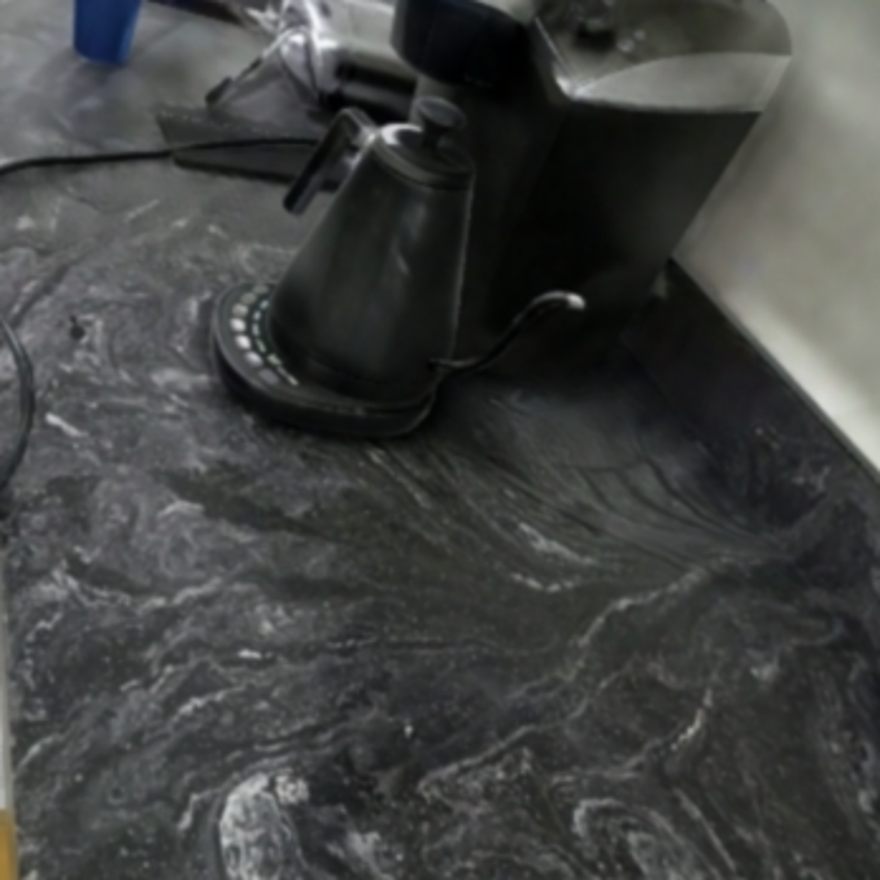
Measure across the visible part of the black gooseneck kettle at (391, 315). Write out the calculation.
Real size ≈ 16.7 cm
Opposite edges: (339, 394), (472, 196)
Apparent size = √((472 - 339)² + (394 - 196)²) = 239 px
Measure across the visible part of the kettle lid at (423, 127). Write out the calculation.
Real size ≈ 5.4 cm
Opposite edges: (423, 99), (423, 181)
Apparent size = 181 - 99 = 82 px
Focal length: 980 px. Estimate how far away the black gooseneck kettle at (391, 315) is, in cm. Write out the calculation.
Distance from the camera = focal length · real size / apparent size = 980 · 16.7 / 239 = 68.5 cm
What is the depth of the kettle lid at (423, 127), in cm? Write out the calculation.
Distance from the camera = focal length · real size / apparent size = 980 · 5.4 / 82 = 64.5 cm
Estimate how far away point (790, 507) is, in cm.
80.2
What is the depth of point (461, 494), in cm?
72.5
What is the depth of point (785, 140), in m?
0.83
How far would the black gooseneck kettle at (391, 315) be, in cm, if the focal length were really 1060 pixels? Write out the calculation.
Distance from the camera = focal length · real size / apparent size = 1060 · 16.7 / 239 = 74.1 cm
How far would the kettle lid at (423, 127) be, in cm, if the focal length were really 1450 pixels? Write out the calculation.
Distance from the camera = focal length · real size / apparent size = 1450 · 5.4 / 82 = 95.5 cm
